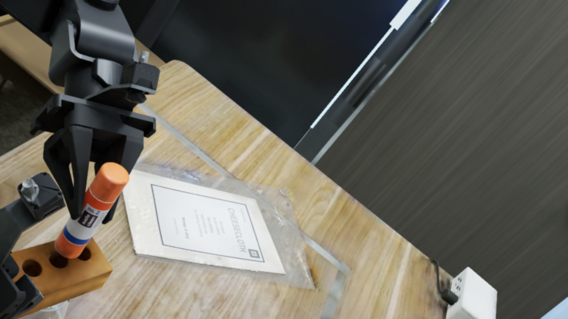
Query: How much is the distance from the clear plastic bag at 264,216 to the orange glue stick at 96,211? I need it in cm. Format: JSON
Result: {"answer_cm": 48.5}
Query: For this image, determine the depth of the orange glue stick at 96,211. I need it in cm. Format: JSON
Result: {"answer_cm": 59.7}
Query: Given the surface at 476,236 and the clear plastic bag at 264,216, return the one closer to the camera. Format: JSON
Result: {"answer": "clear plastic bag at 264,216"}
Query: I want to know how far the surface at 221,195 is from the camera. I need it in cm. Format: JSON
Result: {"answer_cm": 102.4}
